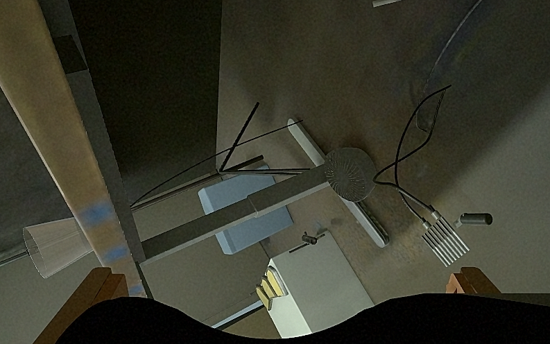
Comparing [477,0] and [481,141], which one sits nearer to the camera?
[477,0]

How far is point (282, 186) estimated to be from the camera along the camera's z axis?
1454 mm

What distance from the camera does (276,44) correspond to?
1.63m

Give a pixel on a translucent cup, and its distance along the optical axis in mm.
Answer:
(68,240), 626 mm

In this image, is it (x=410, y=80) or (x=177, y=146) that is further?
(x=177, y=146)

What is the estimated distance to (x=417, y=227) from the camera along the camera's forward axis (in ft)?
4.13

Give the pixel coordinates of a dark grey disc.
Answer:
[359, 175]

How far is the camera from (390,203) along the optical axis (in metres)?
1.34

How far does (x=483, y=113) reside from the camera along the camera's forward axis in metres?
0.93

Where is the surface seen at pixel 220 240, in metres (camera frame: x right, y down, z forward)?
(-0.289, 0.361, 2.008)

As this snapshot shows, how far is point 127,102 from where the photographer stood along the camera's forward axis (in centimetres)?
117.7

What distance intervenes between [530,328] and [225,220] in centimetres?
134.4

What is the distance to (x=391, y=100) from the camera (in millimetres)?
1173

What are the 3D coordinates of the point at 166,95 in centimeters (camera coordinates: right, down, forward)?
(-34.6, -24.3, 123.5)

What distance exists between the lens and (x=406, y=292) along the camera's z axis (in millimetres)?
1428

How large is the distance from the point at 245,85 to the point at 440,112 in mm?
1180

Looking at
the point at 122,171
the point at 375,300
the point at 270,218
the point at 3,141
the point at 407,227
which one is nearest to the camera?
the point at 3,141

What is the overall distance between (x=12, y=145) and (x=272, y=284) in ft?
3.62

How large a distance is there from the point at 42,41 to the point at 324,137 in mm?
1433
